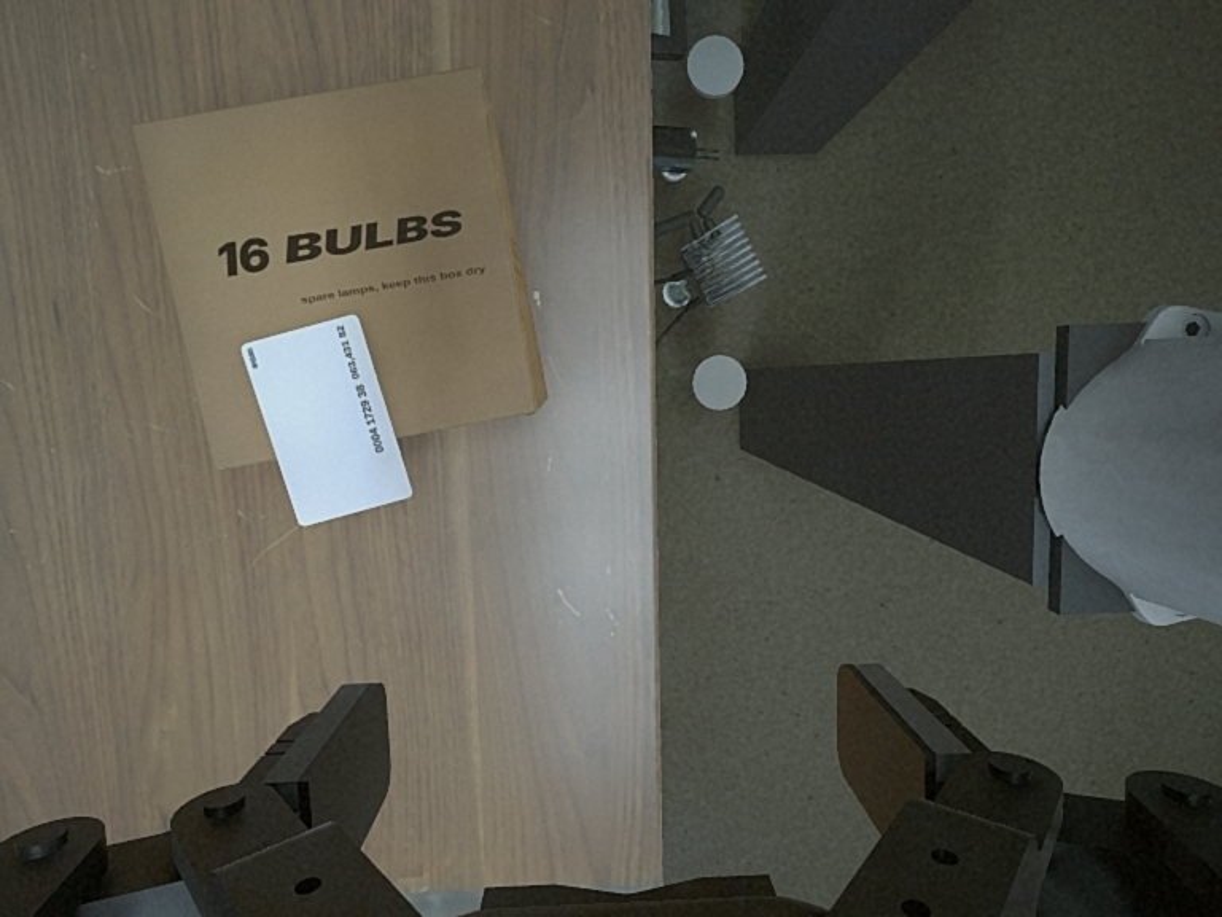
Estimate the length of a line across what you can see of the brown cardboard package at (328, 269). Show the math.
Actual size ≈ 15.4 cm
Edges: (172, 297), (517, 236)
Size in pixels = √((517 - 172)² + (297 - 236)²) = 350 px
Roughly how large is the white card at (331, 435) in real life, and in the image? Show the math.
Actual size ≈ 8.5 cm
Edges: (298, 329), (355, 512)
Size in pixels = √((355 - 298)² + (512 - 329)²) = 192 px
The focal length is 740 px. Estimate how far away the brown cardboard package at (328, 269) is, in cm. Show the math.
Distance from the camera = focal length · actual size / size in pixels = 740 · 15.4 / 350 = 32.6 cm
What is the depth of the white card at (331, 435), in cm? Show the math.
Distance from the camera = focal length · actual size / size in pixels = 740 · 8.5 / 192 = 32.8 cm
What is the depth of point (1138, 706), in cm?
138.6
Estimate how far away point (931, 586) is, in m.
1.348
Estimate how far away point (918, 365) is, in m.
0.590
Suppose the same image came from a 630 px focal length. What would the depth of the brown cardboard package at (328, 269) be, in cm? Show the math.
Distance from the camera = focal length · actual size / size in pixels = 630 · 15.4 / 350 = 27.7 cm
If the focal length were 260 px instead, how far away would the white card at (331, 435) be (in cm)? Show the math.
Distance from the camera = focal length · actual size / size in pixels = 260 · 8.5 / 192 = 11.5 cm
